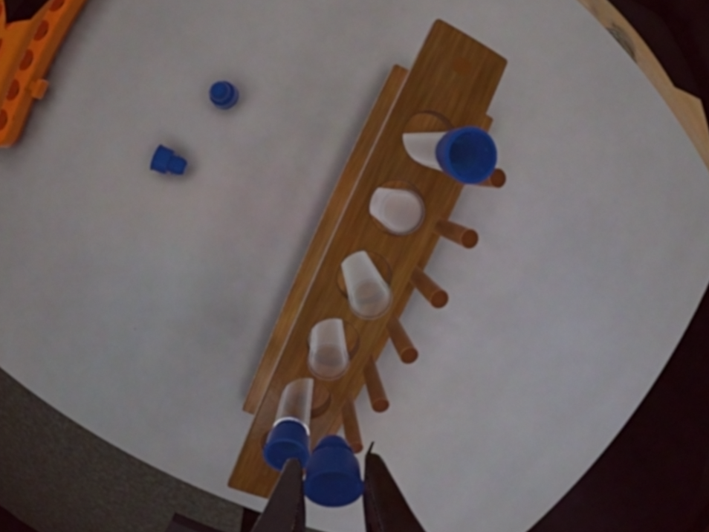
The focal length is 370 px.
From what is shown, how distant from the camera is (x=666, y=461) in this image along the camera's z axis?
2.547 feet

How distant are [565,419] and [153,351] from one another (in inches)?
13.73

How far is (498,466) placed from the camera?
0.287 m

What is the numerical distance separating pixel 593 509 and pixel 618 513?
125mm

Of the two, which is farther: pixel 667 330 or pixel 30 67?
pixel 667 330

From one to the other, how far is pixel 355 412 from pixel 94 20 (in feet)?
1.008

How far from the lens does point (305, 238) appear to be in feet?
0.717

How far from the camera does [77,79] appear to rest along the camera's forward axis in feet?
0.571

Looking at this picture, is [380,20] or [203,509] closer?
[380,20]

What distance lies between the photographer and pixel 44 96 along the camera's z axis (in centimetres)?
17.2

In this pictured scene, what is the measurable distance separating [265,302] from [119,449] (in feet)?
3.601

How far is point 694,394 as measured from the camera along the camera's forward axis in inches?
31.06

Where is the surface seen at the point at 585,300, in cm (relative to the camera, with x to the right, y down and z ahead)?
(18.3, 2.7, 25.4)

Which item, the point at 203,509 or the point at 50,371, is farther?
the point at 203,509

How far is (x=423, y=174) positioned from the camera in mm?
135

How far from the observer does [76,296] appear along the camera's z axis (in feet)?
0.684

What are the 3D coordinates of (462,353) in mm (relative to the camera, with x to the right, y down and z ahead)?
(77, 62, 250)
